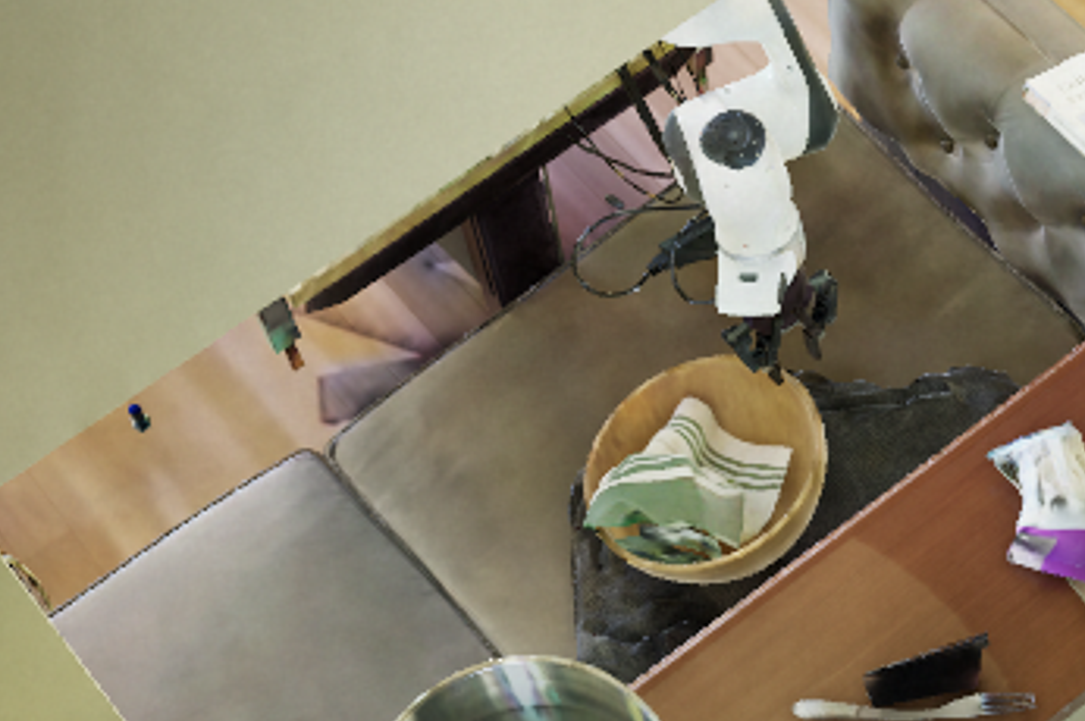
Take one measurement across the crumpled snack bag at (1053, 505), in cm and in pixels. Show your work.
Physical size ≈ 12.8 cm
Endpoints: (1040, 433), (1066, 576)
Size in pixels = √((1066 − 1040)² + (576 − 433)²) = 145 px
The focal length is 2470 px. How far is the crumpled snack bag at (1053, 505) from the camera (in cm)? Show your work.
Distance = focal length × physical size ÷ size in pixels = 2470 × 12.8 ÷ 145 = 218.0 cm
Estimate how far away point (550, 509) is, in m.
2.955
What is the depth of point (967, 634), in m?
2.153
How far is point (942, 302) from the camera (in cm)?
302.6
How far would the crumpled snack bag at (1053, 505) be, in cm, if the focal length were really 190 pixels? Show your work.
Distance = focal length × physical size ÷ size in pixels = 190 × 12.8 ÷ 145 = 16.8 cm
